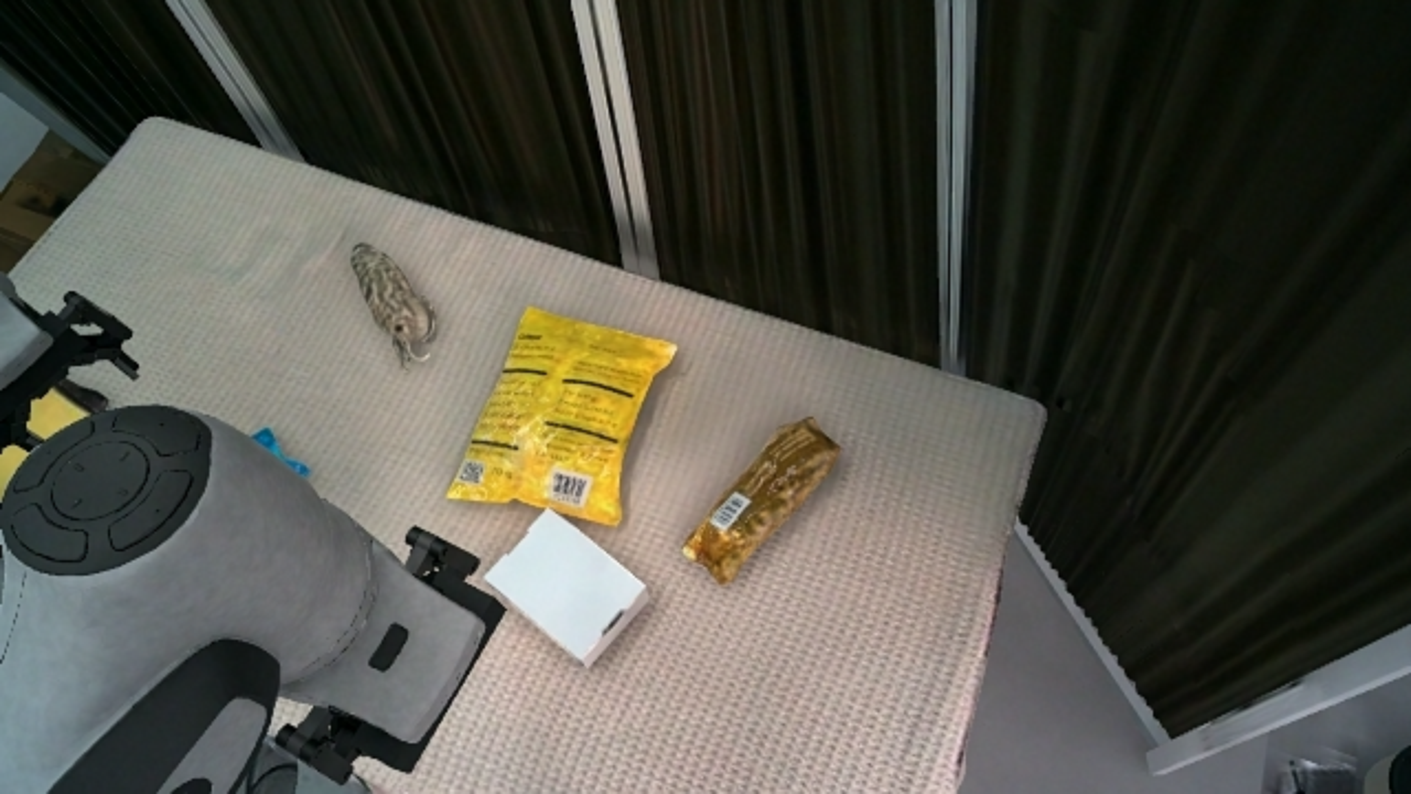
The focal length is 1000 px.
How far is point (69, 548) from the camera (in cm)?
32.9
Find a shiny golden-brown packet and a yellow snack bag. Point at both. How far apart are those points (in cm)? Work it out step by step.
Shiny golden-brown packet: pixel (711, 543), depth ≈ 96.3 cm
Yellow snack bag: pixel (550, 455), depth ≈ 100.3 cm
Offset in the image plane ≈ 18.2 cm
Depth offset = 100.3 − 96.3 = 4.0 cm
Distance = √(offset in the image plane² + depth offset²) = √(18.2² + 4.0²) = 18.6 cm
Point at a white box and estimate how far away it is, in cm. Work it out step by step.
Location: (563, 574)
Opposite edges: (518, 545), (620, 630)
Size in the image = √((620 − 518)² + (630 − 545)²) = 133 px
Real size ≈ 13.0 cm
Depth = focal length × real size ÷ size in the image = 1000 × 13.0 ÷ 133 = 97.7 cm
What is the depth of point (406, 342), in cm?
111.7
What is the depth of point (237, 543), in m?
0.359
